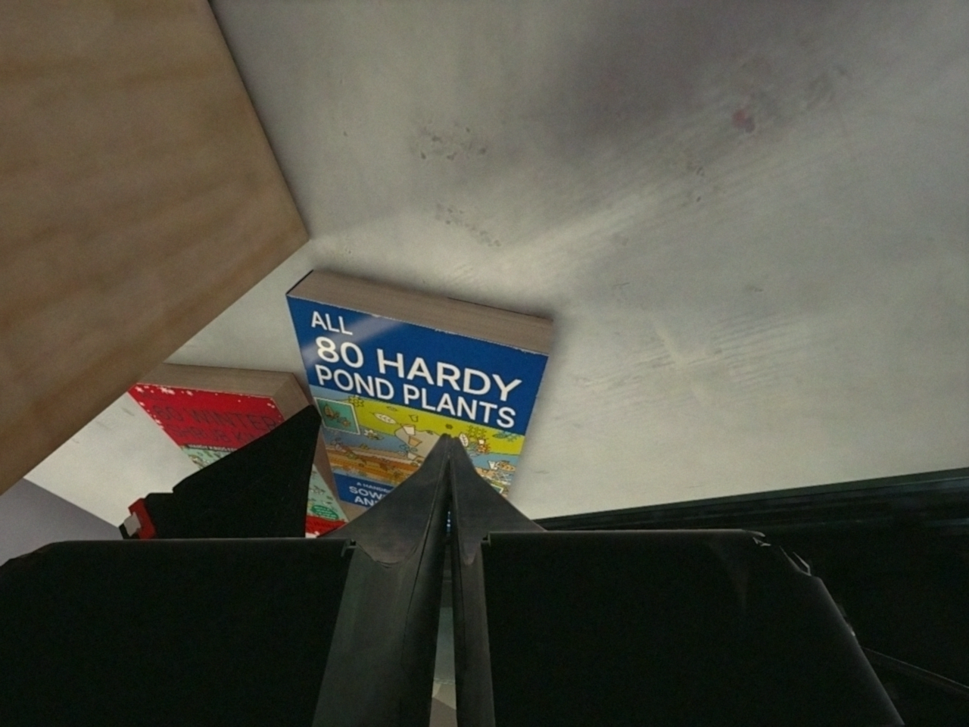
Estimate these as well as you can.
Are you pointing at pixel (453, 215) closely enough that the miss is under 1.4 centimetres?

No

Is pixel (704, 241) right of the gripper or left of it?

Right

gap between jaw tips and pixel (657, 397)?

14.0 centimetres

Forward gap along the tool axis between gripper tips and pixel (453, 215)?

9.4 centimetres

